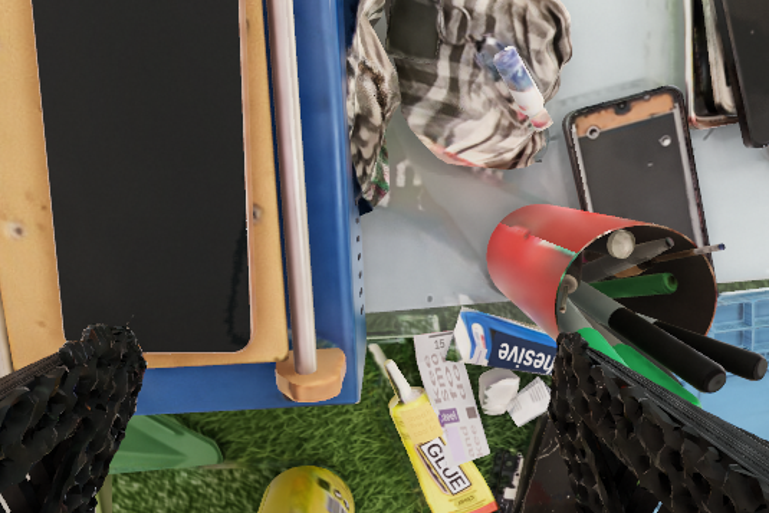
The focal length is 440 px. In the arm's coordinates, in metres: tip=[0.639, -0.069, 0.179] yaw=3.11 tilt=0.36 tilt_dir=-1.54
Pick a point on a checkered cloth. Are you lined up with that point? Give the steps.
Checkered cloth: pixel (469, 84)
Going straight down, the gripper lands at: (362, 233)
Error right in the picture ~ 0.059 m
Error up in the picture ~ 0.093 m
Picture right, in the arm's axes = (cos(yaw), sin(yaw)) = (cos(3.11), sin(3.11)) = (-1.000, 0.032)
Picture up, in the arm's axes = (-sin(yaw), cos(yaw)) = (-0.032, -1.000)
Move = error right * picture right + error up * picture up = 0.059 * (-1.000, 0.032) + 0.093 * (-0.032, -1.000) = (-0.062, -0.091) m
Target = tip + move = (0.639, -0.069) + (-0.062, -0.091) = (0.577, -0.160) m
Length of the move = sqrt((-0.062)**2 + (-0.091)**2) = 0.110 m
Lined up (within 0.02 m)? 0.110 >= 0.02, so no
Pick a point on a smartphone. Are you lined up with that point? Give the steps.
Smartphone: pixel (178, 260)
Going straight down, the gripper lands at: (362, 233)
Error right in the picture ~ -0.067 m
Error up in the picture ~ 0.004 m
Picture right, in the arm's axes = (cos(yaw), sin(yaw)) = (cos(3.11), sin(3.11)) = (-1.000, 0.032)
Picture up, in the arm's axes = (-sin(yaw), cos(yaw)) = (-0.032, -1.000)
Move = error right * picture right + error up * picture up = -0.067 * (-1.000, 0.032) + 0.004 * (-0.032, -1.000) = (0.067, -0.006) m
Target = tip + move = (0.639, -0.069) + (0.067, -0.006) = (0.706, -0.075) m
Length of the move = sqrt(0.067**2 + (-0.006)**2) = 0.067 m
Lined up (within 0.02 m)? 0.067 >= 0.02, so no
